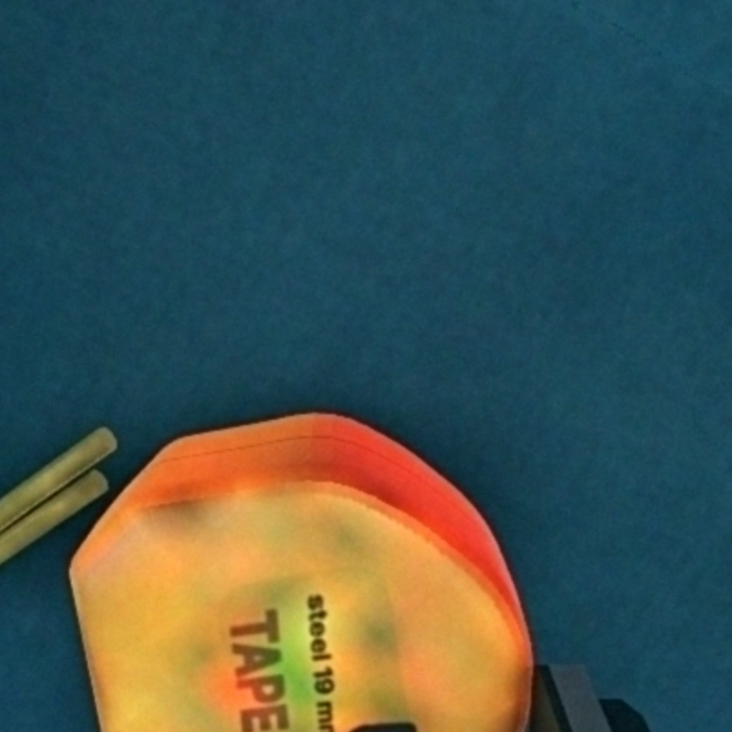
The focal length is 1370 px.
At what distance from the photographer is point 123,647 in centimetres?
19.6

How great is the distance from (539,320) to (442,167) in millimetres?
29

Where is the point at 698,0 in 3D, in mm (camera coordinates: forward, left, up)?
(211, -50, 55)

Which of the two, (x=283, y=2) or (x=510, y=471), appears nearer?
(x=283, y=2)

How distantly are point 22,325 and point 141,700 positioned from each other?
0.064 m

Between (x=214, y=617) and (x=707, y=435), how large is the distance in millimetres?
88

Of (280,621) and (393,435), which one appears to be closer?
(280,621)

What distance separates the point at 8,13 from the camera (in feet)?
0.684

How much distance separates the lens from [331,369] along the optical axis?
0.735 feet

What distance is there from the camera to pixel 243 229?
218mm

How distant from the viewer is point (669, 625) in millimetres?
237

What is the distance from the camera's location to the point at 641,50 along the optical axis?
0.698ft

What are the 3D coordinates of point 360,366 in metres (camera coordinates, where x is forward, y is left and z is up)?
(0.224, 0.001, 0.000)

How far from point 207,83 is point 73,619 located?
9.4cm

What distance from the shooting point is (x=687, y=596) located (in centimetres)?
23.6

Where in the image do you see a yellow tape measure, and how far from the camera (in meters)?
(265,641), 0.196 meters

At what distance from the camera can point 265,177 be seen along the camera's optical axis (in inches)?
8.50
